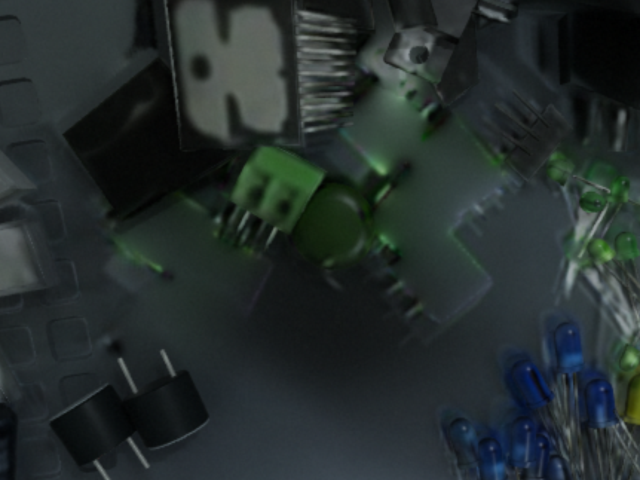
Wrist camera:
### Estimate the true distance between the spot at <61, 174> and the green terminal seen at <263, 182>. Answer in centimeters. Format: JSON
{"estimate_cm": 3.6}

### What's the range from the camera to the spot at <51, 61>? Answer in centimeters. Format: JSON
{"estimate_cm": 15.5}

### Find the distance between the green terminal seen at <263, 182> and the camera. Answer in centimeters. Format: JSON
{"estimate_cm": 14.7}

